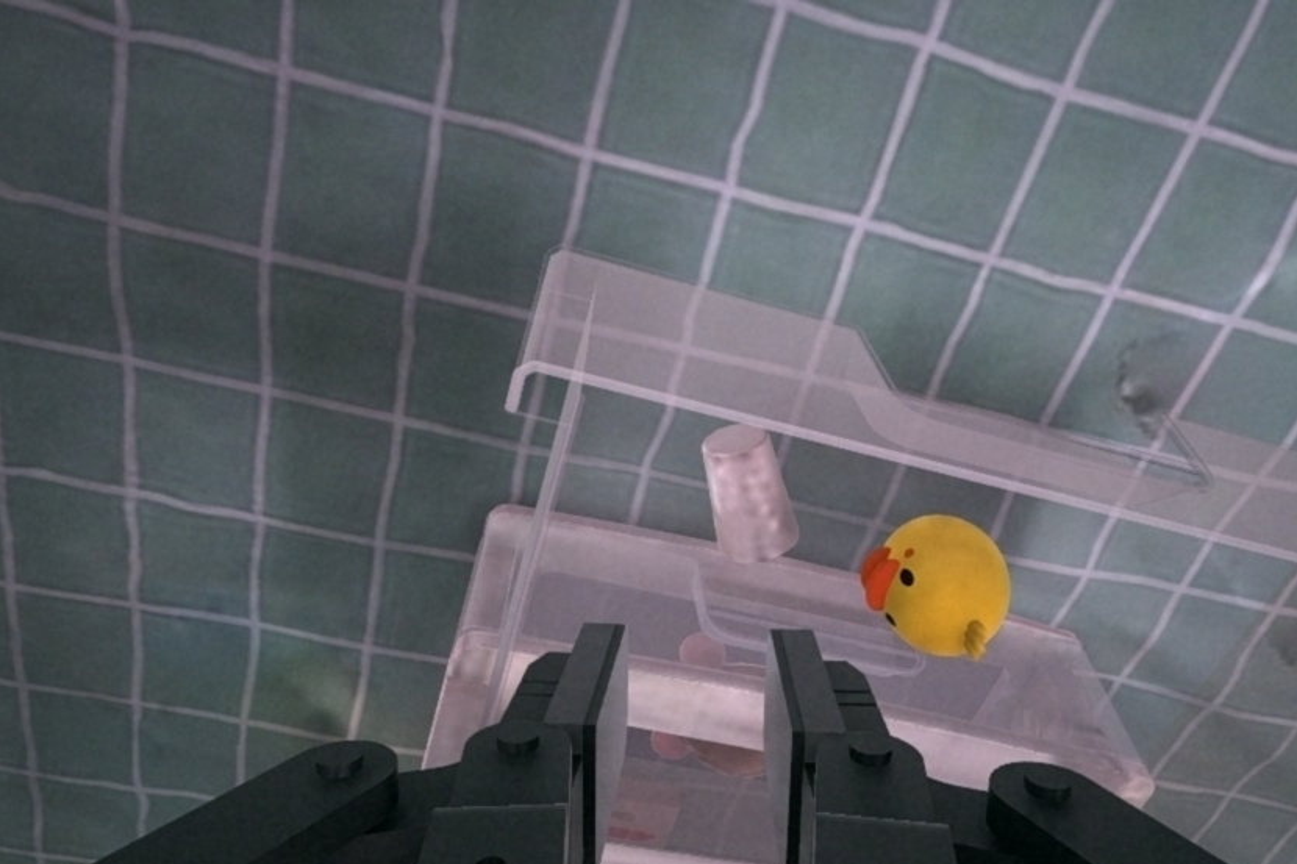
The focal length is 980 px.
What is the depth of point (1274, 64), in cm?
25.7
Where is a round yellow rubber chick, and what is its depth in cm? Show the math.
Position in the image: (944, 589)
Endpoints: (891, 535), (994, 634)
Size in pixels = sqrt((994 - 891)^2 + (634 - 535)^2) = 143 px
True size ≈ 3.2 cm
Depth = focal length * true size / size in pixels = 980 * 3.2 / 143 = 21.9 cm
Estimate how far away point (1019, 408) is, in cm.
30.9
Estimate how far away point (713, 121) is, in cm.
26.1
